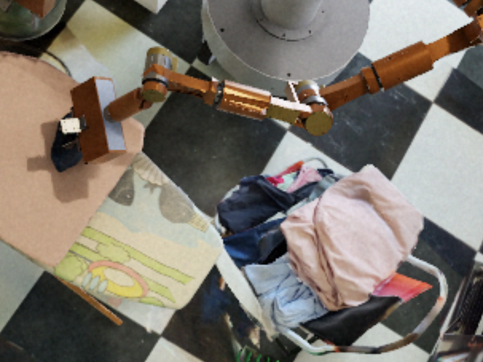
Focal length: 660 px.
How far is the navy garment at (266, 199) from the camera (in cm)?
208.0
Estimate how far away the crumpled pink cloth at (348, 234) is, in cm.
184.3
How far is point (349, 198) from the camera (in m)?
1.887
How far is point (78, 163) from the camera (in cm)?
144.4
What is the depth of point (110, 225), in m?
1.439
